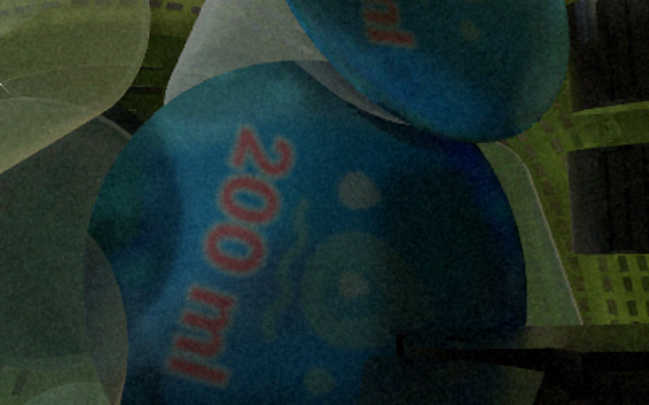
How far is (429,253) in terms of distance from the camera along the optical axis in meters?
0.10

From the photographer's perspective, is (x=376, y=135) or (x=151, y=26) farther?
(x=151, y=26)

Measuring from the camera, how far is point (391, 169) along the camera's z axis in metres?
0.10

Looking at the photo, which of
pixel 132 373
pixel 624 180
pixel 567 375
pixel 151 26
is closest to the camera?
pixel 567 375

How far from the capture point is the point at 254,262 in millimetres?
96

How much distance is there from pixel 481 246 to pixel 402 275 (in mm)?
15

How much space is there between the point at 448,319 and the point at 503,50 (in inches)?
1.93

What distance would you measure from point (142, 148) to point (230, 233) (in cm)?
1.9

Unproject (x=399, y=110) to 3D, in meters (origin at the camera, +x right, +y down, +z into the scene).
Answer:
(0.011, -0.014, 0.097)

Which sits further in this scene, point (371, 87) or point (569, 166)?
point (569, 166)

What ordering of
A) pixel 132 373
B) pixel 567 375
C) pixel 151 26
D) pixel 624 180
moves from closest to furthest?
pixel 567 375 → pixel 132 373 → pixel 624 180 → pixel 151 26

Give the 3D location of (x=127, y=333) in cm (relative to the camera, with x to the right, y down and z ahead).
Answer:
(-2.9, 1.9, 9.1)

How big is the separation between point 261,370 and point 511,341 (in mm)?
38

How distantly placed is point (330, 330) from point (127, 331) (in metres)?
0.03

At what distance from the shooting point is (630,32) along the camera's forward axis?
0.13m

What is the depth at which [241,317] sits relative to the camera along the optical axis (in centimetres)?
9.5

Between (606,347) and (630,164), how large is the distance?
7.5 centimetres

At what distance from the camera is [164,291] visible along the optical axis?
9.3 cm

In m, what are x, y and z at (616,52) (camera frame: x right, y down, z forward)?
(0.057, -0.030, 0.130)

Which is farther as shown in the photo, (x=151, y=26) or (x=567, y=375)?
(x=151, y=26)

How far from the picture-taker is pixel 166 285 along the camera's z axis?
93 mm

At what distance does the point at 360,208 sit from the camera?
102mm

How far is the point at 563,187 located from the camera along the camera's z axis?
0.19m
